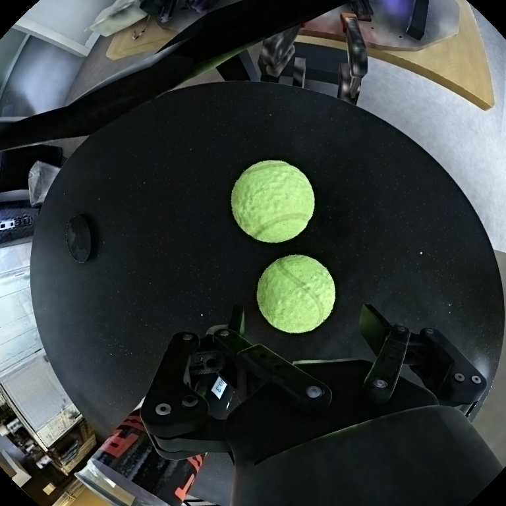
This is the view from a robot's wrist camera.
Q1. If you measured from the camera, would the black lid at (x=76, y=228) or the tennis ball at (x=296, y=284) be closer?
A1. The tennis ball is closer to the camera.

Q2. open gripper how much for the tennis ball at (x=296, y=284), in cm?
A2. Approximately 6.5 centimeters.

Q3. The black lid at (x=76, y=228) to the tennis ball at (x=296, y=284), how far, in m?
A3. ~0.333 meters

